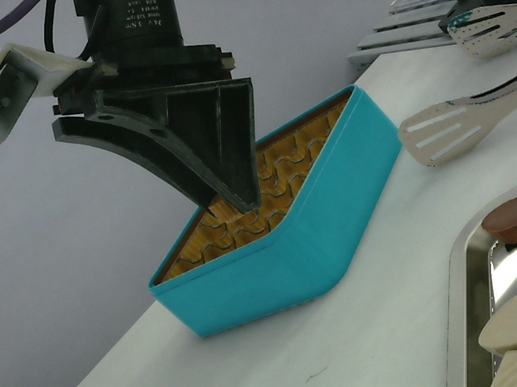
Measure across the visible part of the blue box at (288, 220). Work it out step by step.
True size ≈ 23.7 cm
Opposite edges: (190, 330), (385, 113)
Size in pixels = sqrt((385 - 190)^2 + (330 - 113)^2) = 292 px
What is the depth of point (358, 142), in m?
0.627
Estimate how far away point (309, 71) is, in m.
0.980
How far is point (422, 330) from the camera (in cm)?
45.3
